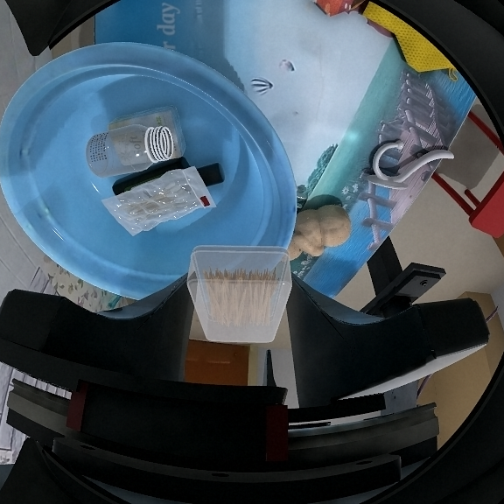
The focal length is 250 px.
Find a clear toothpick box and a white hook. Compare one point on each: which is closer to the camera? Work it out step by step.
Clear toothpick box: at (262, 281), depth ~ 12.1 cm
White hook: at (398, 181), depth ~ 21.6 cm
Comparison: 12.1 < 21.6
Answer: clear toothpick box
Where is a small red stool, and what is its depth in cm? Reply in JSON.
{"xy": [499, 218], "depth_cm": 51.5}
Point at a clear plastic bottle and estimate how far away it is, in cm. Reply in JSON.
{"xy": [115, 152], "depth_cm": 17.0}
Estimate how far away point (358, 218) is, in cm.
28.6
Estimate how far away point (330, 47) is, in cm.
14.2
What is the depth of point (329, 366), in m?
0.073
